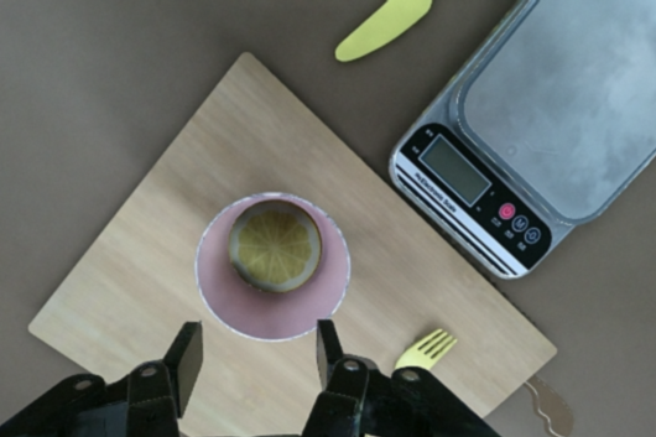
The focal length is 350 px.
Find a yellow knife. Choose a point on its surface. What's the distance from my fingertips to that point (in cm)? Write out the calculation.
Where the fingertips would meet: at (263, 340), depth: about 16.6 cm
Yellow knife: at (370, 31), depth: about 23.4 cm
Ahead = object depth - fingertip depth = 23.4 - 16.6 = 6.8 cm
Right of the fingertips: about 6.5 cm
Down from the fingertips: about -19.0 cm
Straight-line distance = sqrt(ahead^2 + right^2 + down^2) = sqrt(6.8^2 + 6.5^2 + (-19.0)^2) = 21.2 cm
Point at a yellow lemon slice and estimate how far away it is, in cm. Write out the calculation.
Pixel: (274, 239)
Edge pixels: (254, 204), (296, 288)
Size in pixels = sqrt((296 - 254)^2 + (288 - 204)^2) = 94 px
Real size: about 5.7 cm
Depth = focal length * real size / size in pixels = 350 * 5.7 / 94 = 21.2 cm
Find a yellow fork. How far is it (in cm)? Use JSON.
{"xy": [411, 360], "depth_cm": 27.7}
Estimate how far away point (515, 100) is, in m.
0.22
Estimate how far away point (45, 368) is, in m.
0.29
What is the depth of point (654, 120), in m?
0.23
